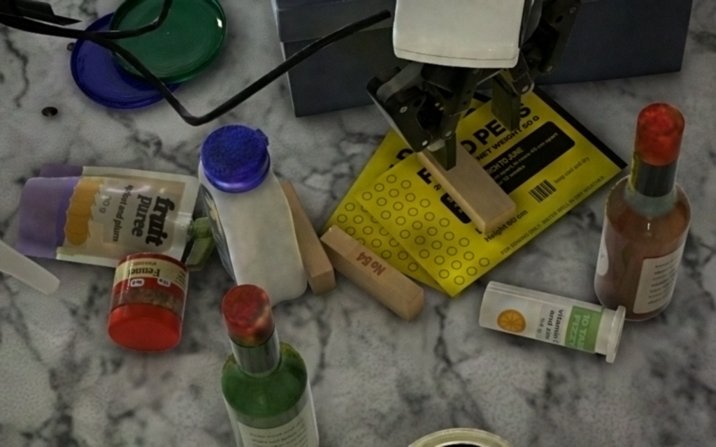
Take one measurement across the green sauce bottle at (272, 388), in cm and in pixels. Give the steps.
Actual span ≈ 4.8 cm
Opposite edges: (223, 397), (309, 382)
Span in pixels = √((309 − 223)² + (397 − 382)²) = 87 px
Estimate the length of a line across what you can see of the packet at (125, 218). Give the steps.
Actual span ≈ 11.4 cm
Opposite edges: (18, 206), (192, 226)
Span in pixels = √((192 − 18)² + (226 − 206)²) = 175 px
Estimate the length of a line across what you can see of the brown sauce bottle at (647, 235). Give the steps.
Actual span ≈ 4.9 cm
Opposite edges: (602, 228), (685, 242)
Span in pixels = √((685 − 602)² + (242 − 228)²) = 84 px
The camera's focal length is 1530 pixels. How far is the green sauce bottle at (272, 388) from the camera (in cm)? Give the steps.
Depth = focal length × actual span / span in pixels = 1530 × 4.8 / 87 = 84.4 cm
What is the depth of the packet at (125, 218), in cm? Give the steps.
Depth = focal length × actual span / span in pixels = 1530 × 11.4 / 175 = 99.7 cm
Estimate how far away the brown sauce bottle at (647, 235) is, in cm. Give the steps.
Depth = focal length × actual span / span in pixels = 1530 × 4.9 / 84 = 89.3 cm
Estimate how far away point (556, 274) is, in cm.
98.1
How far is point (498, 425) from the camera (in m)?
0.927
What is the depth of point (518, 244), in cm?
98.9
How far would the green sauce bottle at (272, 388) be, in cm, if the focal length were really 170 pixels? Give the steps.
Depth = focal length × actual span / span in pixels = 170 × 4.8 / 87 = 9.4 cm
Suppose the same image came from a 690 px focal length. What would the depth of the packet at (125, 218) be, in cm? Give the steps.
Depth = focal length × actual span / span in pixels = 690 × 11.4 / 175 = 44.9 cm
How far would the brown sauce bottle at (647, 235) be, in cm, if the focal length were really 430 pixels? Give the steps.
Depth = focal length × actual span / span in pixels = 430 × 4.9 / 84 = 25.1 cm
